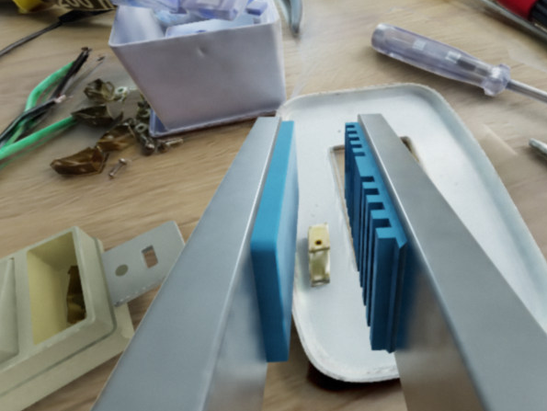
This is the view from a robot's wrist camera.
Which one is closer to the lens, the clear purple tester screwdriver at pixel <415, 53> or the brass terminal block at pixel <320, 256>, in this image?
brass terminal block
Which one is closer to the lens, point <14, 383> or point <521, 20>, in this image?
point <14, 383>
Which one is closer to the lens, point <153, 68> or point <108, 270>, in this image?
point <108, 270>
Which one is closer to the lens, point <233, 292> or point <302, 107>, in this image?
point <233, 292>
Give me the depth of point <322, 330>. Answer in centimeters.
11.2
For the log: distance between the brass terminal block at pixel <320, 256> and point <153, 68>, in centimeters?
10.0
